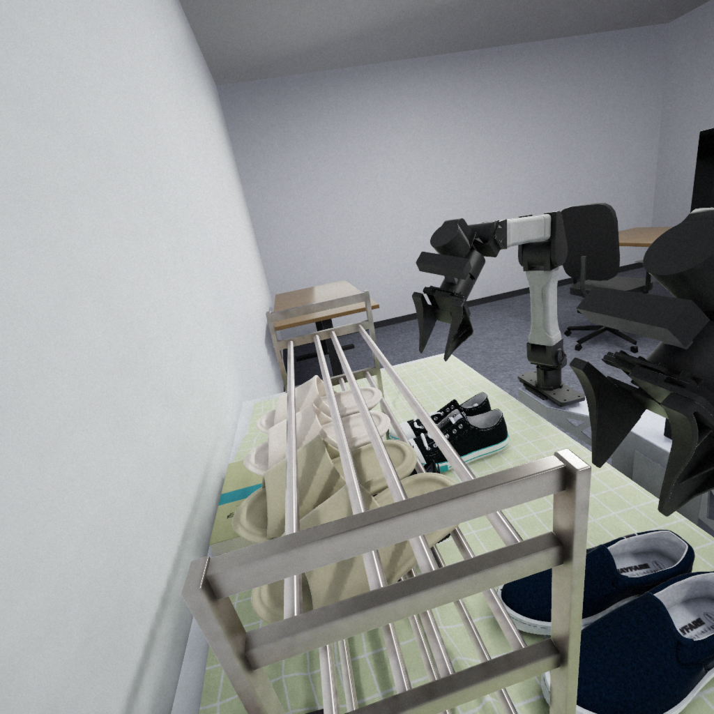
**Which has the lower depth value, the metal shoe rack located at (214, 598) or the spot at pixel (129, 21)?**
The metal shoe rack located at (214, 598)

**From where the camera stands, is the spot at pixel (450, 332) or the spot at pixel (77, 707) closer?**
The spot at pixel (77, 707)

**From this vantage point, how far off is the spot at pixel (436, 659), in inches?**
11.7 in

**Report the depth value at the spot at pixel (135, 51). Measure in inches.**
41.6 in

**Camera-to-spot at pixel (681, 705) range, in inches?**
15.1 in

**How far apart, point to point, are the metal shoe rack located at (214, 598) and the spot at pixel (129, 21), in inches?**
59.4 in

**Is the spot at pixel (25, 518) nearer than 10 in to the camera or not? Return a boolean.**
False

